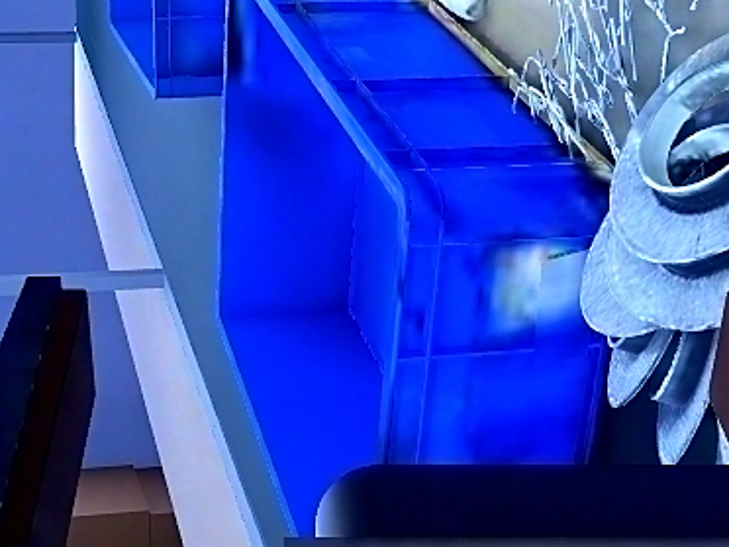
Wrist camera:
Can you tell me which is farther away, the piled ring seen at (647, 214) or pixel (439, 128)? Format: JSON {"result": "pixel (439, 128)"}
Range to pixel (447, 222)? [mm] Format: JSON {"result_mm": 754}
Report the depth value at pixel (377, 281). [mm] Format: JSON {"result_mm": 1298}
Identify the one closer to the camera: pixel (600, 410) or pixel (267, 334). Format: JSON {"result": "pixel (600, 410)"}
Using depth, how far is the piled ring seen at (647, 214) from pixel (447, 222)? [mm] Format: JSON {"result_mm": 138}
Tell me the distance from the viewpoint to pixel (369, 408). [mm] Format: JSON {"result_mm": 1221}
